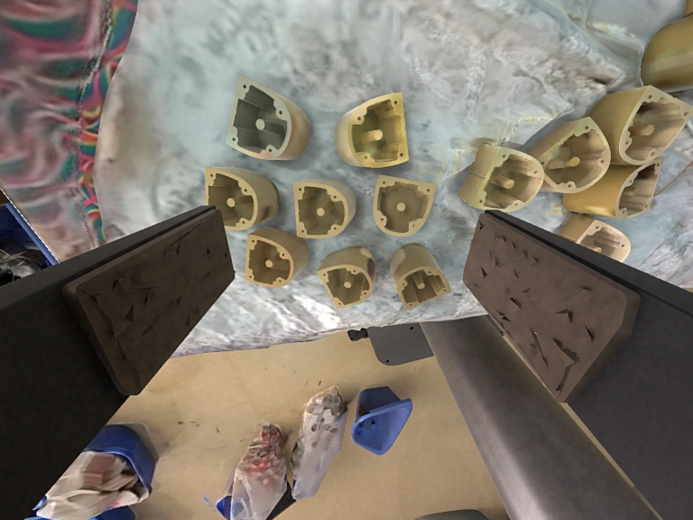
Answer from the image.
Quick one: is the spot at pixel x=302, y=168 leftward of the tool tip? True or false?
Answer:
True.
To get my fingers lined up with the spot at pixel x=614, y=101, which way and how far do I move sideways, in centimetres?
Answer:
For the spot at pixel x=614, y=101: 20.6 cm to the right.
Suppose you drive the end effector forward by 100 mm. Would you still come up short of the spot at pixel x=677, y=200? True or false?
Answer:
True.
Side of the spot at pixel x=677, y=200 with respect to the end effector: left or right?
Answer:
It's right for the spot at pixel x=677, y=200.
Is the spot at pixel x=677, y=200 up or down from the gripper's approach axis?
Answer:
To aim directly at the spot at pixel x=677, y=200, the end effector must shift, in its own frame, down.
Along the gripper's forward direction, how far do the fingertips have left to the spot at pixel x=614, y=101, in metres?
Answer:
0.153 m more.
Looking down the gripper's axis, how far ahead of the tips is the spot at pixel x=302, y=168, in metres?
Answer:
That'd be 0.160 m.
